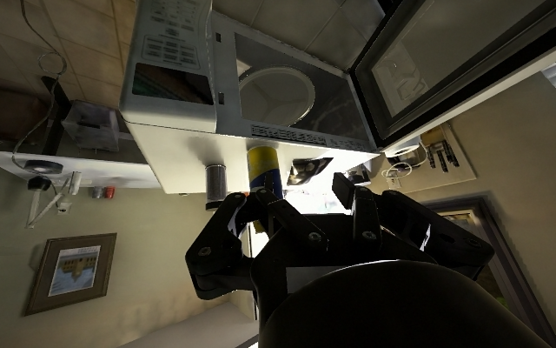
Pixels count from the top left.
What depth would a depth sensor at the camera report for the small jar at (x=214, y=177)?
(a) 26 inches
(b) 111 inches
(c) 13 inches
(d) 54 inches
c
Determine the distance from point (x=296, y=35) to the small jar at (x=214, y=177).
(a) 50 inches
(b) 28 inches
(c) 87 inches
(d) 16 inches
d
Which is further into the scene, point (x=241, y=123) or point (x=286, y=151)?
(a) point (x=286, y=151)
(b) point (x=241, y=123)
a
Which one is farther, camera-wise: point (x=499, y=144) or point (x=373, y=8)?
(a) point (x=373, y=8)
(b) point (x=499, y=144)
b
